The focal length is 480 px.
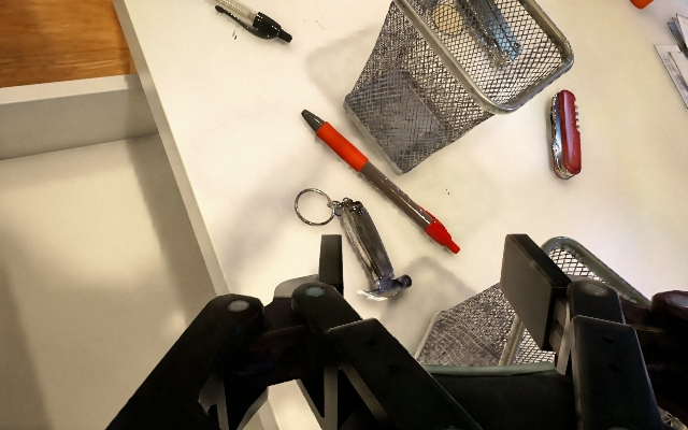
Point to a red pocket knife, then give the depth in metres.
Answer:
(569, 138), 0.413 metres

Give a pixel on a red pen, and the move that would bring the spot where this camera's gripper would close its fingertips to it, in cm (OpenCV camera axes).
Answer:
(354, 159), offset (-2.0, -5.2, 15.0)

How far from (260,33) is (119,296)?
22.5 centimetres

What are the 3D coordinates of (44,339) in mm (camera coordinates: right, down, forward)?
(-214, 89, 343)

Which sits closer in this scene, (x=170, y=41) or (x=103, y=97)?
(x=170, y=41)

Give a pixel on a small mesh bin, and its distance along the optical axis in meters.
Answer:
(414,117), 0.369 meters

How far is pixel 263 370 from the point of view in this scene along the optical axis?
0.383 ft

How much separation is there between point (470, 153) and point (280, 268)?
188mm

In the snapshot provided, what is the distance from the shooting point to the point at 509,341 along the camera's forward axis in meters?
0.196

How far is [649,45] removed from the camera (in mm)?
568

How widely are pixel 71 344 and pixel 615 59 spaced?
0.588m

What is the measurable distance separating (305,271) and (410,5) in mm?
158

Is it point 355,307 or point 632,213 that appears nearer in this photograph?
point 355,307

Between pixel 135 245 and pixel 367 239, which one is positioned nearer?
pixel 367 239

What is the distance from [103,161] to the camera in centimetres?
40.7

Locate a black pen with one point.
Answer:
(259,23)

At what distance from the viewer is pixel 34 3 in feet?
3.510

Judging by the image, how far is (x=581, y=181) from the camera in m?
0.424

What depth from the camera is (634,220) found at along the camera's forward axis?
43.3 cm

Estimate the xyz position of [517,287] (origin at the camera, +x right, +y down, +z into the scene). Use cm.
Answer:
(5.6, 2.3, 15.4)

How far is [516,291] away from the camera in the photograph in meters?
0.155
